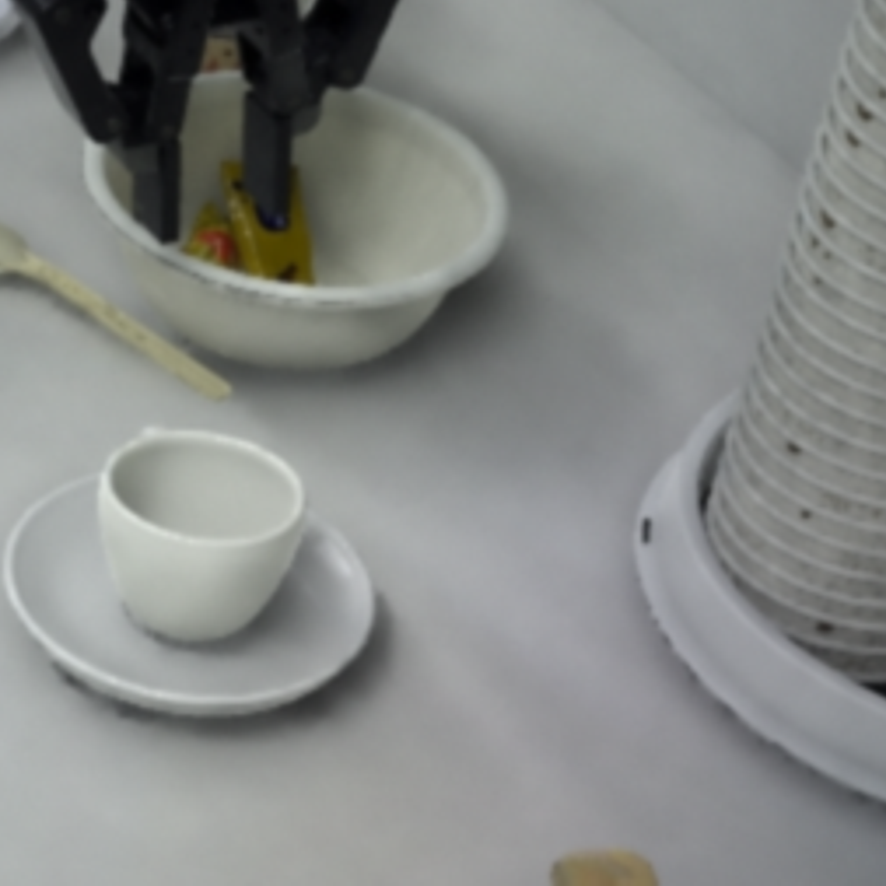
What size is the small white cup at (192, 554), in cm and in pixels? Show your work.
Physical size ≈ 6.8 cm
Endpoints: (176, 636), (216, 434)
Apparent size = √((216 - 176)² + (636 - 434)²) = 206 px
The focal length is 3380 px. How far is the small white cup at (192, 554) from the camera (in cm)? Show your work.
Depth = focal length × physical size / apparent size = 3380 × 6.8 / 206 = 111.6 cm
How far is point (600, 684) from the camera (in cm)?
107.4
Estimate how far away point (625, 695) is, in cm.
107.1
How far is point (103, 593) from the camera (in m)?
1.08
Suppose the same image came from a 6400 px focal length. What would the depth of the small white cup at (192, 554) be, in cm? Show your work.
Depth = focal length × physical size / apparent size = 6400 × 6.8 / 206 = 211.3 cm
